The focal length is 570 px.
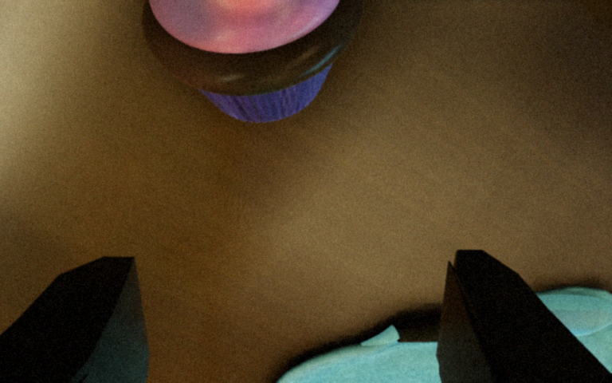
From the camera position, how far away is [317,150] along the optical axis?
178 mm

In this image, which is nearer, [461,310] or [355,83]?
[461,310]

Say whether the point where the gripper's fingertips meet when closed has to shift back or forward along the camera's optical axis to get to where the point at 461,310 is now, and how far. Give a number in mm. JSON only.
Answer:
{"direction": "back", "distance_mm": 17}

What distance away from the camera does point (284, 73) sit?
118mm

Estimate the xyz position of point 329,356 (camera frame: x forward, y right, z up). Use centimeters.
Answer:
(21.2, 0.9, -6.1)

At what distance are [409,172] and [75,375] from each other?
0.13 m

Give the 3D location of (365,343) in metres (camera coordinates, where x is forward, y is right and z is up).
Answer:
(0.211, 0.022, -0.056)

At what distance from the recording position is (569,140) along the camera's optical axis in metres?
0.18

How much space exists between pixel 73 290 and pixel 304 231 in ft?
0.36

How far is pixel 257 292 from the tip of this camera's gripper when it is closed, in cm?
10.0

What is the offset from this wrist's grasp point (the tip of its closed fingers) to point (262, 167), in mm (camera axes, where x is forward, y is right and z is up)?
(74, -11, 26)

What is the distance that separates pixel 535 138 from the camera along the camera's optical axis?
18.3cm

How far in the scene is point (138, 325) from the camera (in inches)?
3.93

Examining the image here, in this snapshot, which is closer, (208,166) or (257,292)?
(208,166)

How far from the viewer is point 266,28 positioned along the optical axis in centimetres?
11.2

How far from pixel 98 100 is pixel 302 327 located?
108mm

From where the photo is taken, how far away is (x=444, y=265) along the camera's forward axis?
205mm

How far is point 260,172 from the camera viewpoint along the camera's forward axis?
181 millimetres

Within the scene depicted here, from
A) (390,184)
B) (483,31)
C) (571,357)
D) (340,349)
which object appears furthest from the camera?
(340,349)

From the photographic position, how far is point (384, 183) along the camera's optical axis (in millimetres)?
186

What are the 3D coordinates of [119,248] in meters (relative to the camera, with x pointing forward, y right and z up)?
(0.190, -0.062, -0.019)

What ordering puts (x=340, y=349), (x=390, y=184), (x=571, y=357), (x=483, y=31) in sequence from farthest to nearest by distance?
(x=340, y=349), (x=390, y=184), (x=483, y=31), (x=571, y=357)

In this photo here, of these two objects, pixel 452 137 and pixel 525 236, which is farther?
pixel 525 236

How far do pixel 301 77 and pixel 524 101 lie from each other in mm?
88

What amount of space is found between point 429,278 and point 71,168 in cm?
12.6

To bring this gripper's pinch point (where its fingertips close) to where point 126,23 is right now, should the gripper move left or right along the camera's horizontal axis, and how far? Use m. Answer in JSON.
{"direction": "left", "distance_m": 0.046}

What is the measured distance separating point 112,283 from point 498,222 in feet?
0.47
